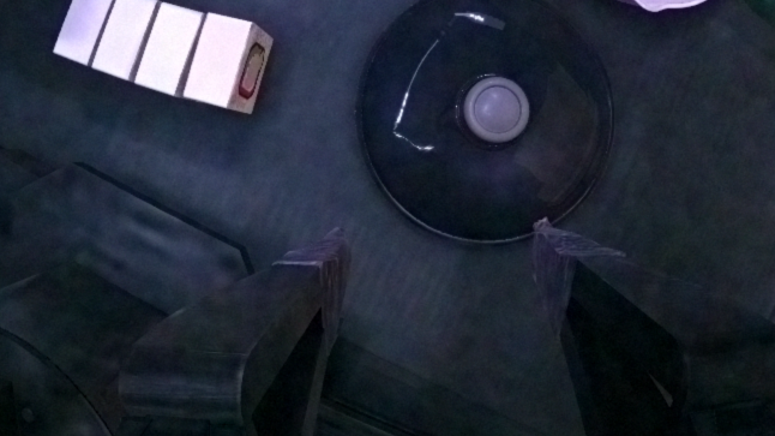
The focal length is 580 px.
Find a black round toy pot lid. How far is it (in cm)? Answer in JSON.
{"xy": [472, 83], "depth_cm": 23.8}
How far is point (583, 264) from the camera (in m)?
0.12
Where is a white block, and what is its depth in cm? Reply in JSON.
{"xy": [89, 10], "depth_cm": 21.3}
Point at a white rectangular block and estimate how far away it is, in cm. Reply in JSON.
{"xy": [176, 42], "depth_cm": 21.6}
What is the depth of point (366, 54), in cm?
25.3
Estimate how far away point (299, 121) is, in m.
0.26
